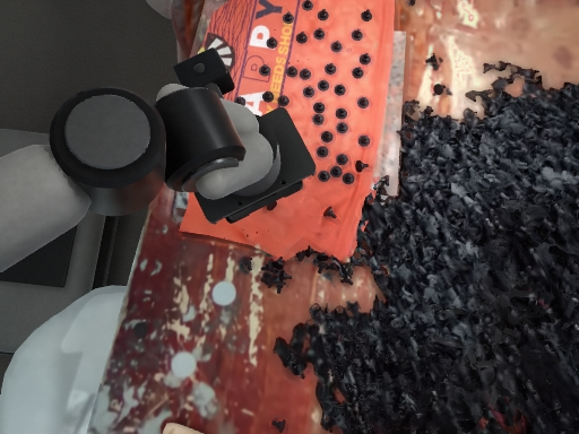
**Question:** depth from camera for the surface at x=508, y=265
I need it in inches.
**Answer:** About 26.2 inches.

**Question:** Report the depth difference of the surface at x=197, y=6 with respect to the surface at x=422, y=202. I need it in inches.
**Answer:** About 16.5 inches.

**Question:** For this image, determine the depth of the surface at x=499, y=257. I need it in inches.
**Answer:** About 26.4 inches.

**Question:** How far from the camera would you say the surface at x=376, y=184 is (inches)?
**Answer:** About 26.9 inches.

